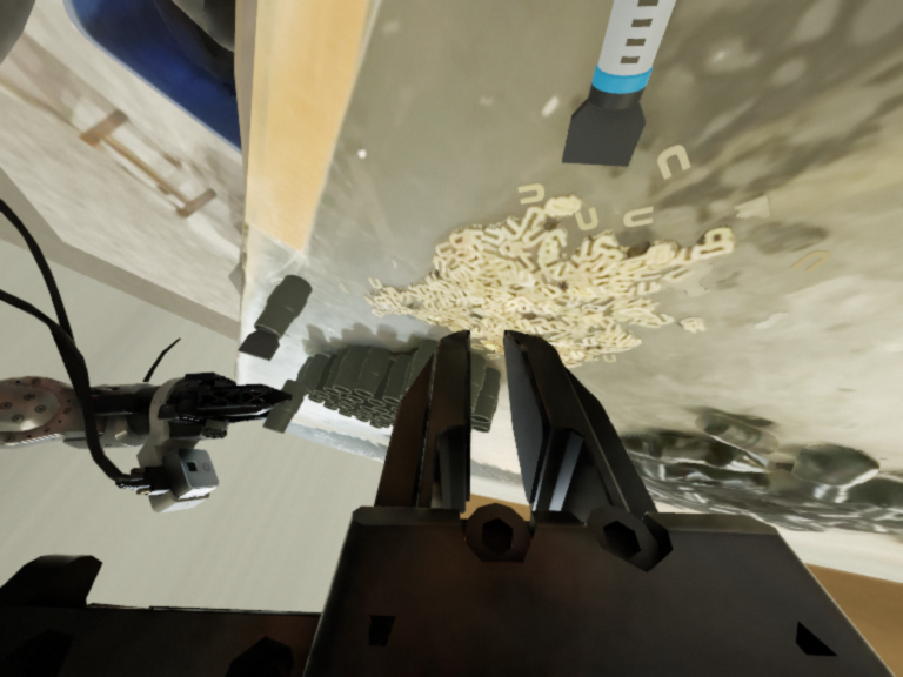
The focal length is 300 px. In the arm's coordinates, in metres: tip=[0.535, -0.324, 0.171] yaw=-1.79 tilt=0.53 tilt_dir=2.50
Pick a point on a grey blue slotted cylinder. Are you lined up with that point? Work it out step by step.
Grey blue slotted cylinder: at (627, 48)
Going straight down, the gripper lands at: (519, 199)
Error right in the image ≈ 0.021 m
Error up in the image ≈ 0.058 m
Image right, in the arm's axes = (cos(yaw), sin(yaw)) = (cos(-1.79), sin(-1.79)) = (-0.217, -0.976)
Image up, in the arm's axes = (-sin(yaw), cos(yaw)) = (0.976, -0.217)
Move = error right * image right + error up * image up = 0.021 * (-0.217, -0.976) + 0.058 * (0.976, -0.217) = (0.052, -0.033) m
Goal = tip + move = (0.535, -0.324) + (0.052, -0.033) = (0.587, -0.357) m
Distance to move = sqrt(0.052^2 + (-0.033)^2) = 0.062 m
Lined up (within 0.02 m)? 0.062 >= 0.02, so no
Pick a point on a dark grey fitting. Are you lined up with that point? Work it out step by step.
Dark grey fitting: at (287, 290)
Going straight down, the gripper lands at: (519, 199)
Error right in the image ≈ -0.165 m
Error up in the image ≈ -0.092 m
Image right, in the arm's axes = (cos(yaw), sin(yaw)) = (cos(-1.79), sin(-1.79)) = (-0.217, -0.976)
Image up, in the arm's axes = (-sin(yaw), cos(yaw)) = (0.976, -0.217)
Move = error right * image right + error up * image up = -0.165 * (-0.217, -0.976) + (-0.092) * (0.976, -0.217) = (-0.054, 0.181) m
Goal = tip + move = (0.535, -0.324) + (-0.054, 0.181) = (0.481, -0.143) m
Distance to move = sqrt((-0.054)^2 + 0.181^2) = 0.189 m
Lined up (within 0.02 m)? 0.189 >= 0.02, so no
